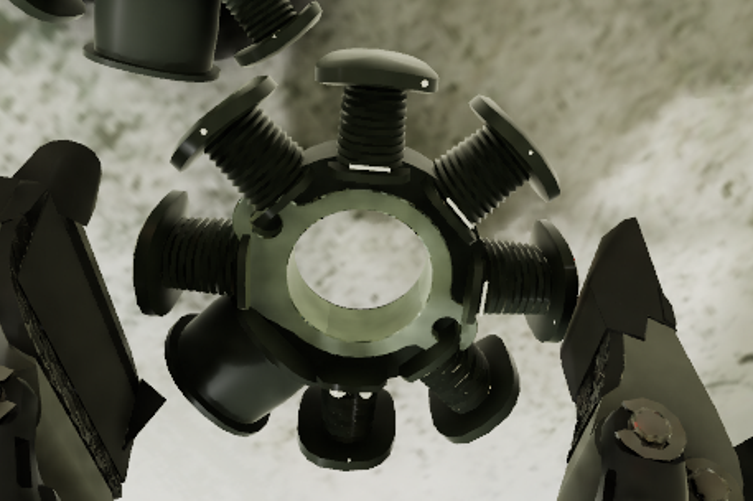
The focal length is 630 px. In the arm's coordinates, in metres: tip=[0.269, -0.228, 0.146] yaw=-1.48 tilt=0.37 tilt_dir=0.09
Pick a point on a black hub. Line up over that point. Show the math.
Black hub: pixel (162, 17)
Where the gripper would land: (360, 161)
Offset right in the picture ≈ -0.043 m
Offset up in the picture ≈ 0.038 m
Picture right, in the arm's axes = (cos(yaw), sin(yaw)) = (cos(-1.48), sin(-1.48)) = (0.091, -0.996)
Picture up, in the arm's axes = (-sin(yaw), cos(yaw)) = (0.996, 0.091)
Move = offset right * picture right + offset up * picture up = -0.043 * (0.091, -0.996) + 0.038 * (0.996, 0.091) = (0.034, 0.046) m
Goal = tip + move = (0.269, -0.228) + (0.034, 0.046) = (0.303, -0.182) m
Length of the move = sqrt(0.034^2 + 0.046^2) = 0.057 m
Lined up before the move (within 0.02 m)? 0.057 >= 0.02, so no
